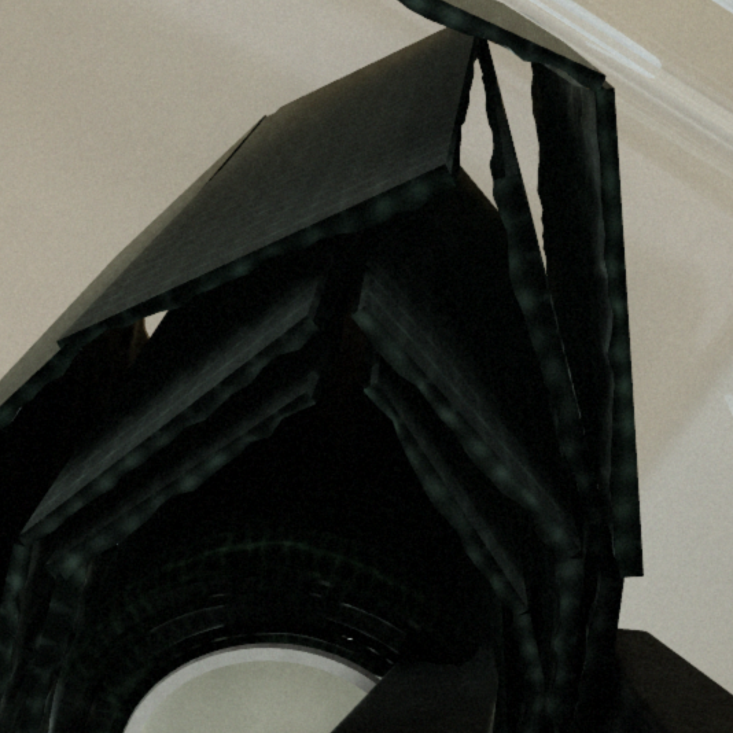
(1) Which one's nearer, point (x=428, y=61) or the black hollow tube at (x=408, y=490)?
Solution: The black hollow tube at (x=408, y=490)
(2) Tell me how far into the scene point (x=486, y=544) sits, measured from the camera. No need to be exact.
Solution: 10 cm
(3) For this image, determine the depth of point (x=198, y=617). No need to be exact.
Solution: 10 cm
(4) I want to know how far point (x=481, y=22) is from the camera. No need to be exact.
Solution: 9 cm
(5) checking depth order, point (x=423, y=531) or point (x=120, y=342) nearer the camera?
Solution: Point (x=423, y=531)
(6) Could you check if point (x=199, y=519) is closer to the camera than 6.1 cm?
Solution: No
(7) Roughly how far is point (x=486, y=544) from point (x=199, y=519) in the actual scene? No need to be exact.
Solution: 2 cm
